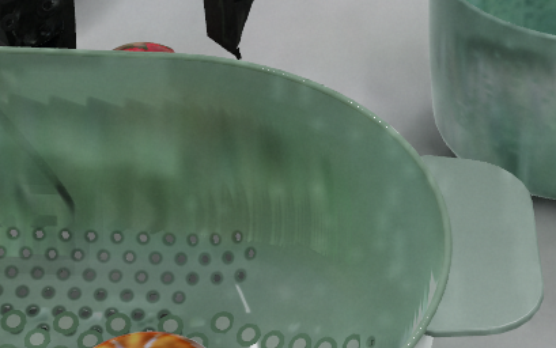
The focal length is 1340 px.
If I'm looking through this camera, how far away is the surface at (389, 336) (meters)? 0.422 metres
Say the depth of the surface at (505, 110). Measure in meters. 0.511 metres
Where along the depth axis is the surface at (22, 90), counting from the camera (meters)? 0.451 metres
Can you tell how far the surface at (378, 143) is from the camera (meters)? 0.414 metres
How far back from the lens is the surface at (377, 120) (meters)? 0.411 metres
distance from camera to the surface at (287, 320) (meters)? 0.456 metres
